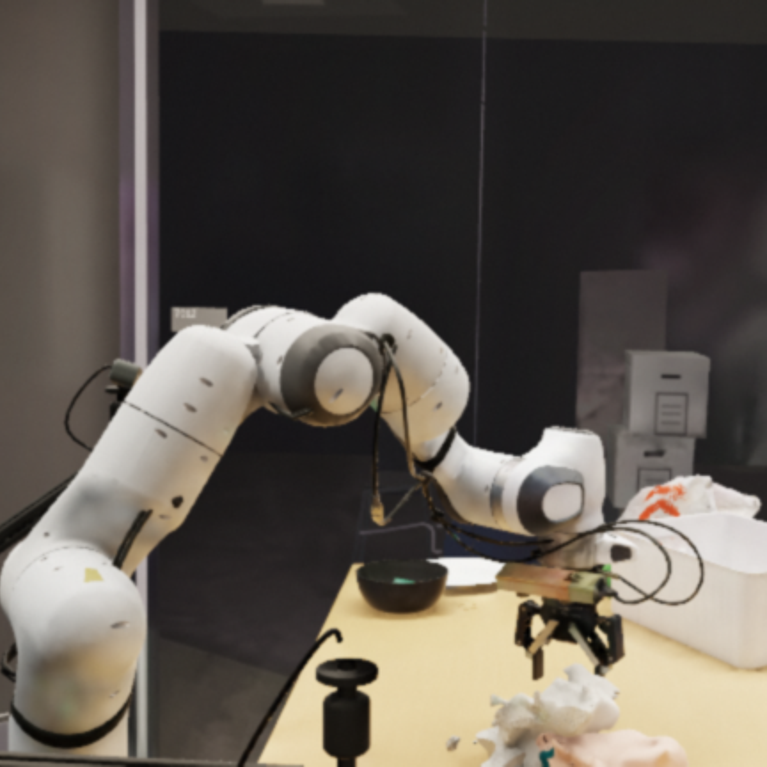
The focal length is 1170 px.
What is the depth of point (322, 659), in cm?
187.0
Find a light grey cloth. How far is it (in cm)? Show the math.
Pixel: (531, 719)
Endpoints: (481, 743), (619, 691)
Size in pixels = sqrt((619 - 481)**2 + (743 - 691)**2) = 147 px
Actual size ~ 18.4 cm
Depth = focal length * actual size / size in pixels = 1170 * 18.4 / 147 = 146.4 cm
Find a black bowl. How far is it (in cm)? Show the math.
Pixel: (377, 576)
Endpoints: (359, 586), (445, 586)
Size in pixels = 445 - 359 = 86 px
Actual size ~ 15.5 cm
Depth = focal length * actual size / size in pixels = 1170 * 15.5 / 86 = 210.9 cm
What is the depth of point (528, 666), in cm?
184.9
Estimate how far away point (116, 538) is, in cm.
116.4
